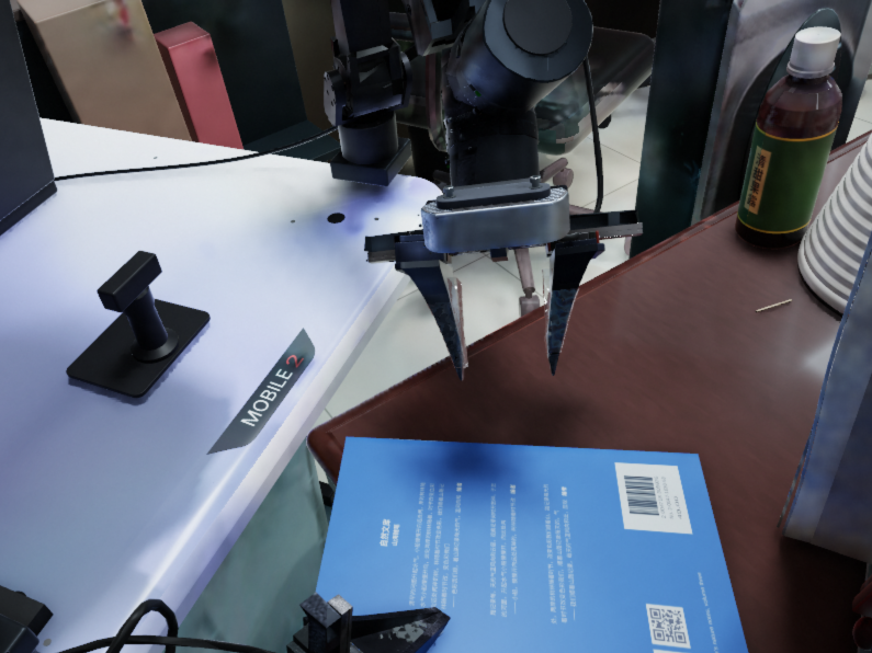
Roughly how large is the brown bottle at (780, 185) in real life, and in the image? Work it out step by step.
True size ~ 14.0 cm
Edges: (765, 248), (808, 79)
Apparent size = sqrt((808 - 765)**2 + (248 - 79)**2) = 174 px
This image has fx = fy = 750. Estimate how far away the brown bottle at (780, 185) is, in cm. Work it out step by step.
Depth = focal length * true size / apparent size = 750 * 14.0 / 174 = 60.3 cm
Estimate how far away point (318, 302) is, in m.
0.696
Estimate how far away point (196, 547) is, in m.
0.531
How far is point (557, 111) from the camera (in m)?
1.405
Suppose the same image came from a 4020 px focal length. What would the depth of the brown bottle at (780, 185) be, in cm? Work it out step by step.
Depth = focal length * true size / apparent size = 4020 * 14.0 / 174 = 323.4 cm
